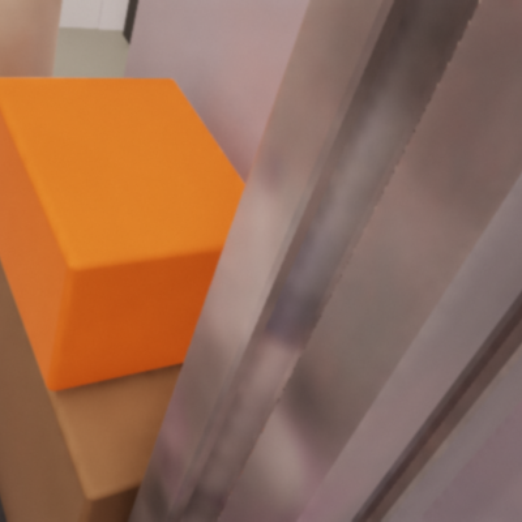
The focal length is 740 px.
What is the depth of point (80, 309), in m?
0.123
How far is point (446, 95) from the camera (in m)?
0.055
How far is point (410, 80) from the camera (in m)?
0.069
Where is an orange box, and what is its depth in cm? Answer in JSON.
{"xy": [65, 158], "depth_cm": 13.3}
